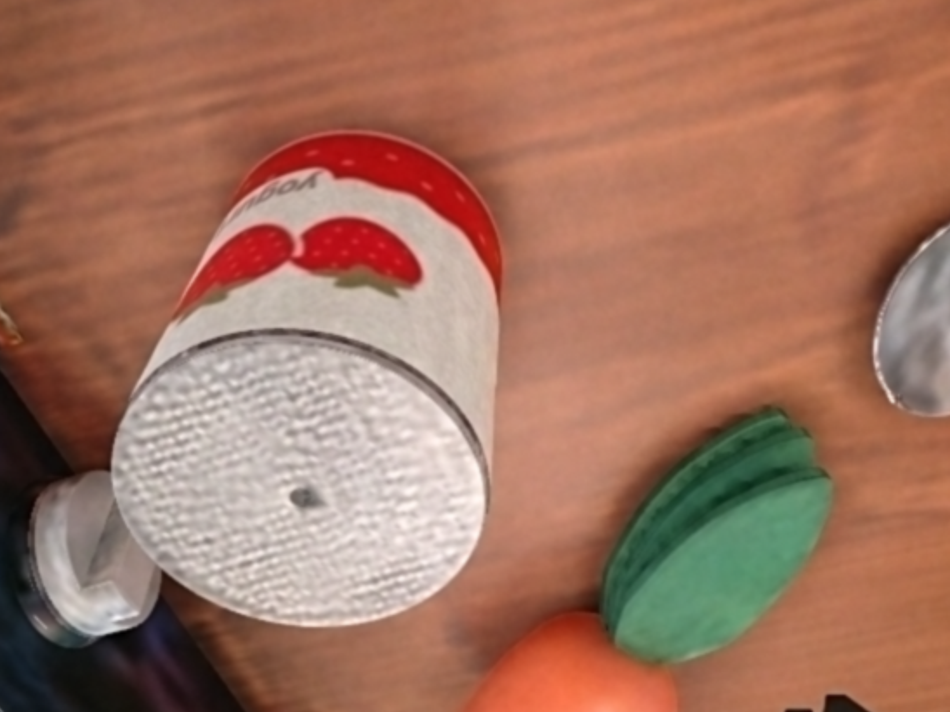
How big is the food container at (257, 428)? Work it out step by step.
Actual size ≈ 7.1 cm
Edge pixels: (233, 611), (454, 168)
Apparent size = √((454 - 233)² + (611 - 168)²) = 495 px
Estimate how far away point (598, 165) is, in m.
0.180
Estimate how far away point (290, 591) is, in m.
0.147
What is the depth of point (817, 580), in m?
0.233
